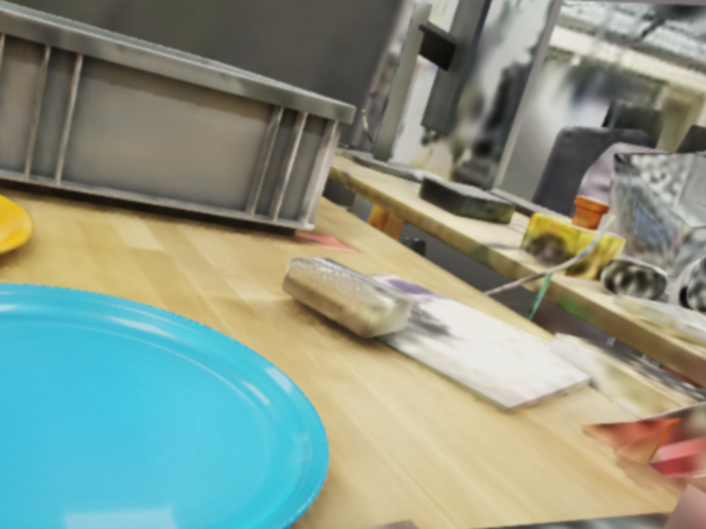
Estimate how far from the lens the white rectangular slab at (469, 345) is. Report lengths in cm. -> Around 43.3 centimeters.
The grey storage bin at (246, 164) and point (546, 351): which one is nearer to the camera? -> Going with point (546, 351).
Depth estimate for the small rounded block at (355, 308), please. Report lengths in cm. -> 38.1 centimeters from the camera.
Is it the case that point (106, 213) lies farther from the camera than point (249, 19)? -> No.
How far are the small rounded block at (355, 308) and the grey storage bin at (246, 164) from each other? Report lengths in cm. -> I'd say 21.5 centimeters.
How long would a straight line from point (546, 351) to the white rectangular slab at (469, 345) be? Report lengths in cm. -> About 6.5 centimeters apart.
